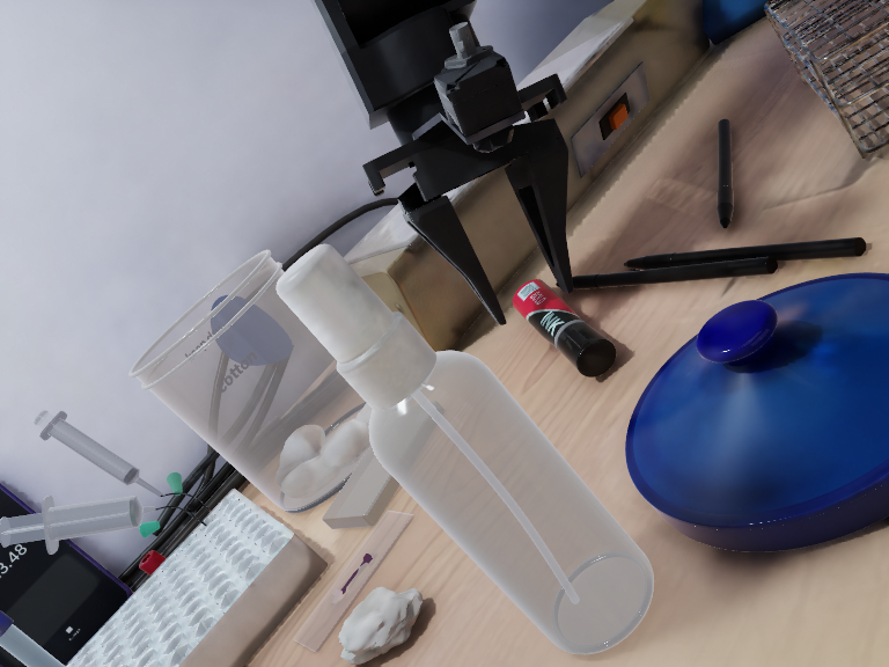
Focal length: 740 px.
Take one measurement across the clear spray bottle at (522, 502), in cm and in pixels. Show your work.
True size ≈ 4.0 cm
Endpoints: (466, 553), (567, 462)
Size in pixels = √((567 - 466)² + (553 - 462)²) = 136 px
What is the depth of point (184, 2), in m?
0.629
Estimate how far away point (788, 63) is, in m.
0.501
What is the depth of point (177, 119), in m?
0.619
